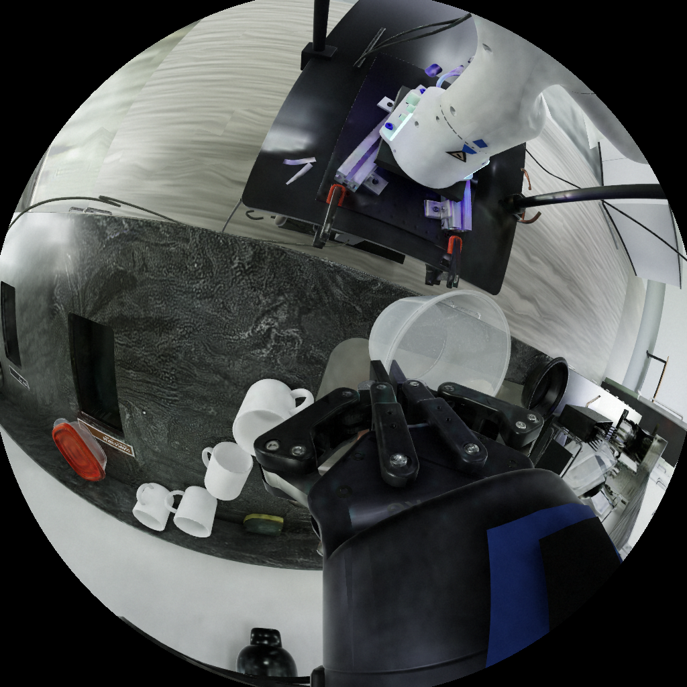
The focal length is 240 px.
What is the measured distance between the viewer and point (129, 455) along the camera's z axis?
342 millimetres

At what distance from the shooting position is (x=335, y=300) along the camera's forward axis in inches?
12.78

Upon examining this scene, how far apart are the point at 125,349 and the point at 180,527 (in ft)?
1.182

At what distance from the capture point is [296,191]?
37.5 cm

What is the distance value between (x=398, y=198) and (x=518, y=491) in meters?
0.474

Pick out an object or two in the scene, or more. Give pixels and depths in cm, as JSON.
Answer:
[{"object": "green yellow sponge", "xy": [263, 524], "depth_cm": 41.8}, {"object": "black round container", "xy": [545, 388], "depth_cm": 46.3}, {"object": "white mug", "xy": [222, 464], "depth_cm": 36.8}]

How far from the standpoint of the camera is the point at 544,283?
136.9 centimetres

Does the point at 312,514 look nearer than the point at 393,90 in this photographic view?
Yes

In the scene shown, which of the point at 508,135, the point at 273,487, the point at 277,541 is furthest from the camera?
the point at 277,541

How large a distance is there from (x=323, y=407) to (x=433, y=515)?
76mm

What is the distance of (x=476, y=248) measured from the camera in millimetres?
458

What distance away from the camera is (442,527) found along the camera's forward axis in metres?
0.030

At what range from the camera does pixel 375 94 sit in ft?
1.017

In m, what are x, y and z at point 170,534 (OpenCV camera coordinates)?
(-0.381, 0.419, 0.321)

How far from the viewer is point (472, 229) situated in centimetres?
44.4

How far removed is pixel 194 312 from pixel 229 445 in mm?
226

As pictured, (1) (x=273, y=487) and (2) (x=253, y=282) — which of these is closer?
(1) (x=273, y=487)

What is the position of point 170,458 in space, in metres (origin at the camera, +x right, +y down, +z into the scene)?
(-0.340, 0.225, 0.357)
